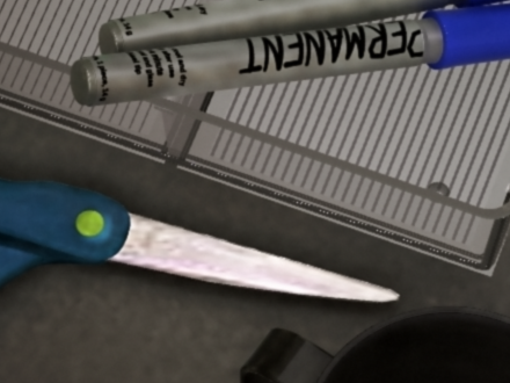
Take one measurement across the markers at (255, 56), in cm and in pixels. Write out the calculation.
Physical size ≈ 1.4 cm
Endpoints: (253, 37), (259, 85)
Size in the image = √((259 - 253)² + (85 - 37)²) = 48 px
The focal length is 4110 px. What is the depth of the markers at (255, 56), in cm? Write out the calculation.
Depth = focal length × physical size / size in the image = 4110 × 1.4 / 48 = 119.9 cm
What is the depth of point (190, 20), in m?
1.213
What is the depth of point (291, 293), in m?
1.233
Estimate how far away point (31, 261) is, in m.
1.234
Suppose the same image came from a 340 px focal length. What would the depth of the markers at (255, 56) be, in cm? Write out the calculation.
Depth = focal length × physical size / size in the image = 340 × 1.4 / 48 = 9.9 cm
